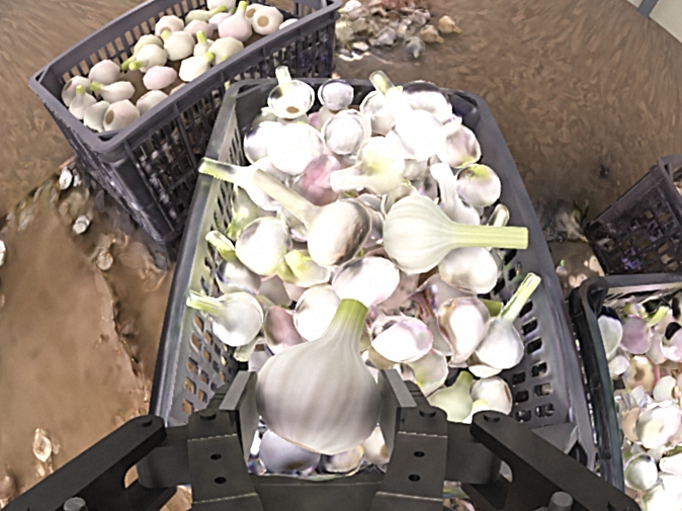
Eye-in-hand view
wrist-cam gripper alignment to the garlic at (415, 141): 83 mm to the right; 142 mm up.
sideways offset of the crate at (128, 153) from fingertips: 215 mm to the left.
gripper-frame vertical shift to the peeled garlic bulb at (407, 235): 60 mm up.
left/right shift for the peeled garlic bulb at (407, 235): 62 mm to the right.
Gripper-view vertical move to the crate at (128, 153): Up.
